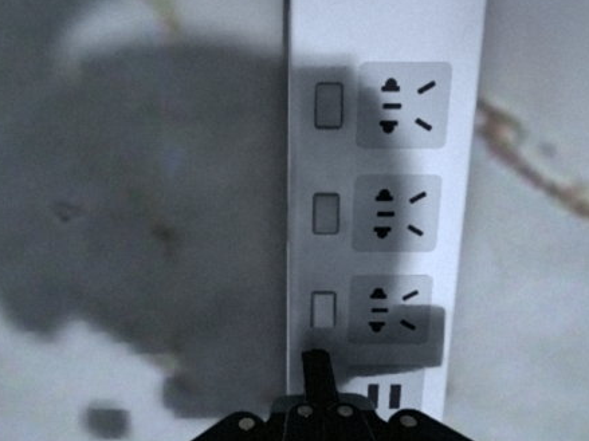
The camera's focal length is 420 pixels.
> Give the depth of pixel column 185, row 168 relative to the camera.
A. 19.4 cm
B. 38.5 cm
A. 19.4 cm
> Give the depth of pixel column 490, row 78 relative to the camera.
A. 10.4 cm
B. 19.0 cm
B. 19.0 cm
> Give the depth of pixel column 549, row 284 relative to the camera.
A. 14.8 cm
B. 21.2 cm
B. 21.2 cm
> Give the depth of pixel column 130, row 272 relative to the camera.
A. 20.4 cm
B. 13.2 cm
A. 20.4 cm
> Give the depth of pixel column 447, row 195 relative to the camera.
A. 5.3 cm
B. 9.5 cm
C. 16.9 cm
C. 16.9 cm
